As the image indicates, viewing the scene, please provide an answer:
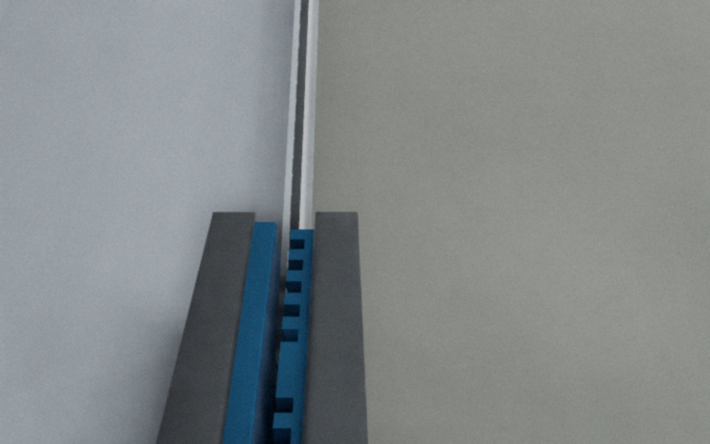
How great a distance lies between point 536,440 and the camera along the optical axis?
0.17m

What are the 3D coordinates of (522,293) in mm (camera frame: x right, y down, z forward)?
(40, 17, 192)

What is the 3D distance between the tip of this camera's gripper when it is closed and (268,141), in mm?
36

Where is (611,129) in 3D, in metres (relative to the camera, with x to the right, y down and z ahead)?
(0.071, -0.026, 0.224)

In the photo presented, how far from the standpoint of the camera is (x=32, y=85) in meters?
0.15

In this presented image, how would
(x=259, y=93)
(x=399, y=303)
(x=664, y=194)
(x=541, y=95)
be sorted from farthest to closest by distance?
(x=541, y=95)
(x=664, y=194)
(x=399, y=303)
(x=259, y=93)

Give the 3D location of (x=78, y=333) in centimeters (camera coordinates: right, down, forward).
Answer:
(-4.4, 1.8, 12.7)

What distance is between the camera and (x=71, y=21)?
163 millimetres

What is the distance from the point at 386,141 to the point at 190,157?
8.6 cm

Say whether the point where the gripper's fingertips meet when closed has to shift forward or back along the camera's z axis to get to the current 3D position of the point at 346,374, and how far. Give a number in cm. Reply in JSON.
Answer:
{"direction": "back", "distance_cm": 2.8}

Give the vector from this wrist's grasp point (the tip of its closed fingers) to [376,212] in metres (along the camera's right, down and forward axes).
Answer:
(0.015, -0.010, 0.089)

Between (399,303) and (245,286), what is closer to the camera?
(245,286)

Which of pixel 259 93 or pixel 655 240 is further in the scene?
pixel 655 240

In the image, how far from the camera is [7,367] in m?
0.12

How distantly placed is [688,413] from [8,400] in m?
0.14

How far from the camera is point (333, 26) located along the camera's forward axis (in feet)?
0.82

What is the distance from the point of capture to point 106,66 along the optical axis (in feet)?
0.51

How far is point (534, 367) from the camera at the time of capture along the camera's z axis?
18.0 centimetres

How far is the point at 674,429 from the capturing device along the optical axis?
0.563ft

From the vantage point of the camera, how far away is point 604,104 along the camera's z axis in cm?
22.9

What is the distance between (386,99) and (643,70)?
0.08 m

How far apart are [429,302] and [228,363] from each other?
0.10 metres

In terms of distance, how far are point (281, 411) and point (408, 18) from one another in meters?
0.18

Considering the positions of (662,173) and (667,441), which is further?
(662,173)

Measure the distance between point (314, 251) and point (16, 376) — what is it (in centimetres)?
5.4

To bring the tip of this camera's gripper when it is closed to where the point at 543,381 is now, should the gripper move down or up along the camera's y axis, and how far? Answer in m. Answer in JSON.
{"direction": "down", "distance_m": 0.028}

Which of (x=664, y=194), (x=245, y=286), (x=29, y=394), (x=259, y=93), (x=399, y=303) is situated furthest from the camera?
(x=664, y=194)
